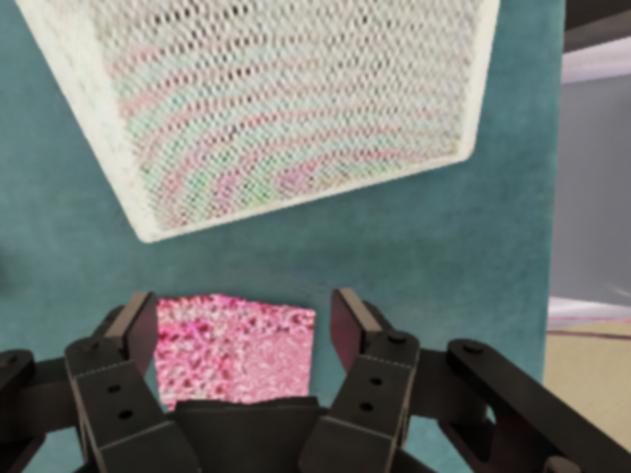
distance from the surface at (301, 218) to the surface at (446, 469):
10.0 inches
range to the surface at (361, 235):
11.2 inches
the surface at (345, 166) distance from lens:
8.9 inches
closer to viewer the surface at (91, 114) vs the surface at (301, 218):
the surface at (91, 114)
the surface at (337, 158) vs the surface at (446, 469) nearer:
the surface at (337, 158)
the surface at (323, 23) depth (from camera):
7.0 inches
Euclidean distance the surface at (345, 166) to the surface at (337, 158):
0.3 inches
